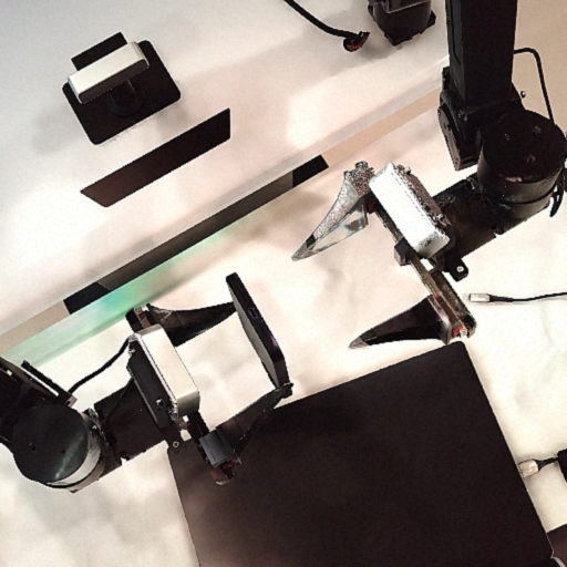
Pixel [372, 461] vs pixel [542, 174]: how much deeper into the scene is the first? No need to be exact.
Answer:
Around 22 cm, I think.
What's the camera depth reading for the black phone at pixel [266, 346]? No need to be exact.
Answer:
About 71 cm from the camera.
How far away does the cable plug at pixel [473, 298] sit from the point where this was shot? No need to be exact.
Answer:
Looks like 97 cm.
